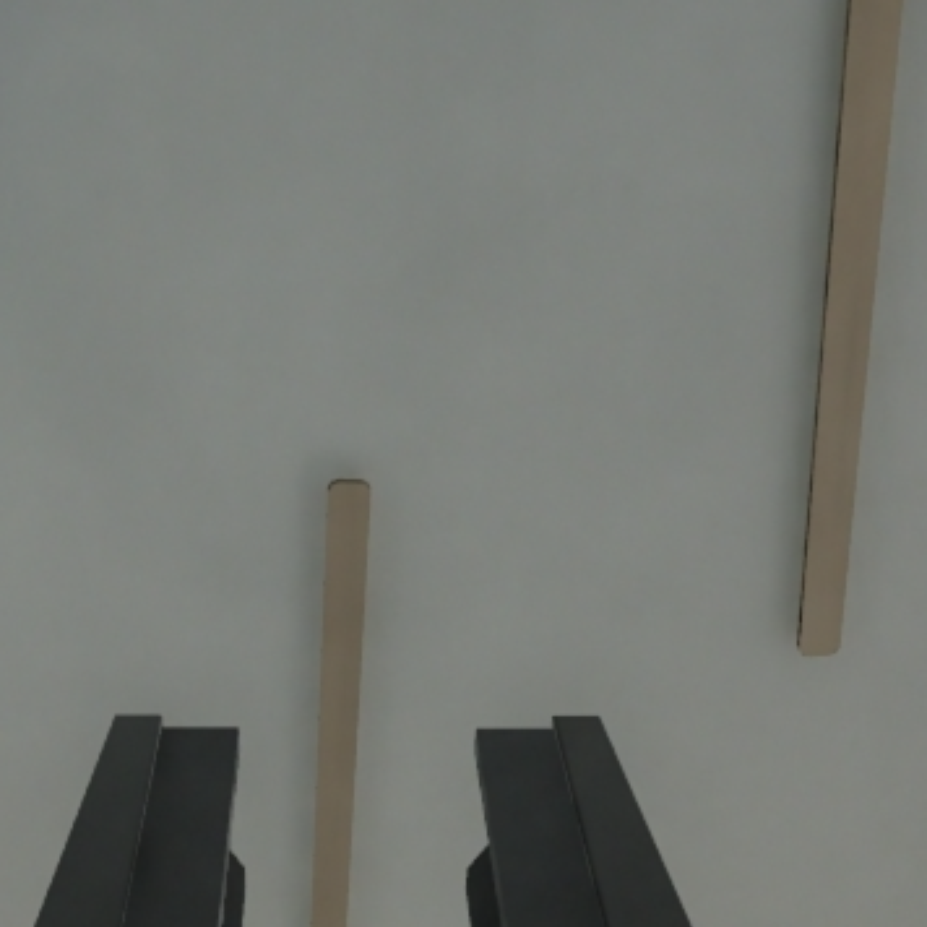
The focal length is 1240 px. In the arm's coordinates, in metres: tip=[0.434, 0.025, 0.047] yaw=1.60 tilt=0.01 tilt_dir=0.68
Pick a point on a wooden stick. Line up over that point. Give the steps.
Wooden stick: pixel (884, 9)
Going straight down, the gripper lands at: (349, 599)
Offset right in the picture ≈ 0.054 m
Offset up in the picture ≈ 0.071 m
Picture right, in the arm's axes = (cos(yaw), sin(yaw)) = (cos(1.60), sin(1.60)) = (-0.029, 1.000)
Picture up, in the arm's axes = (-sin(yaw), cos(yaw)) = (-1.000, -0.029)
Move = offset right · picture right + offset up · picture up = 0.054 · (-0.029, 1.000) + 0.071 · (-1.000, -0.029) = (-0.073, 0.052) m
Target = tip + move = (0.434, 0.025) + (-0.073, 0.052) = (0.361, 0.077) m
Distance to move = √((-0.073)² + 0.052²) = 0.090 m
Lined up already (within 0.02 m)? 0.090 ≥ 0.02, so no
